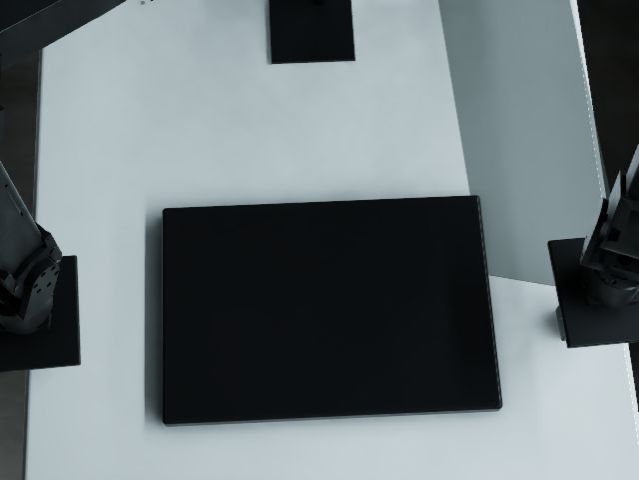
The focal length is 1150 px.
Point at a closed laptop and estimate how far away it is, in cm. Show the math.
Pixel: (315, 277)
Edges: (161, 317), (491, 302)
Size in the image = sqrt((491 - 161)^2 + (317 - 302)^2) = 330 px
True size ≈ 37.8 cm
Depth = focal length * true size / size in the image = 1150 * 37.8 / 330 = 131.7 cm
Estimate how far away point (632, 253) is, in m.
1.105
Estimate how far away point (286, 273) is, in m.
1.329
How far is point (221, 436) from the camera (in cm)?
128.2
